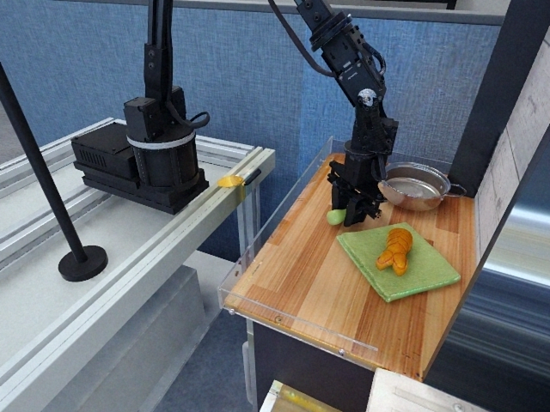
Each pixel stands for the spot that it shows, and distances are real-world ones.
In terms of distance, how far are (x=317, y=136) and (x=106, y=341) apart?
54.4cm

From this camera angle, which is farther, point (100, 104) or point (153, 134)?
point (100, 104)

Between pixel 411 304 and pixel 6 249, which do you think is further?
pixel 6 249

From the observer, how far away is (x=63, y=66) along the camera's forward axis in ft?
3.111

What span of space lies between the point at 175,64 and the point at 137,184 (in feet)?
1.377

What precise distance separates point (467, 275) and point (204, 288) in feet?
2.043

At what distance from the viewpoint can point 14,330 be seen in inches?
14.95

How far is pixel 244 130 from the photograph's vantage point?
0.797 meters

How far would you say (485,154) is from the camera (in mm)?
484

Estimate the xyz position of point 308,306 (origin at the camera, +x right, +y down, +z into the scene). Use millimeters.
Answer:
(36, 108, 355)

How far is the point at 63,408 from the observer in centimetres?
46.8

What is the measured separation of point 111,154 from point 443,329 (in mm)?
478

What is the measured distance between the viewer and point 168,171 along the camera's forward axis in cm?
46.9

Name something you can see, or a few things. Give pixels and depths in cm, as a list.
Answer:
- green handled utensil (336, 215): 44.2 cm
- silver metal pot (413, 181): 55.8 cm

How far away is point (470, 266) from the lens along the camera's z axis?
404mm

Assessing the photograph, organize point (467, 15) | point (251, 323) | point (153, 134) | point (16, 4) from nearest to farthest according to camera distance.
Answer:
point (251, 323) < point (153, 134) < point (467, 15) < point (16, 4)

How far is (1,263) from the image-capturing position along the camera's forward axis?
1.456 ft

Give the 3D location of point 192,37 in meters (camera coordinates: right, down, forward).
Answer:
(-0.179, -0.368, 0.725)
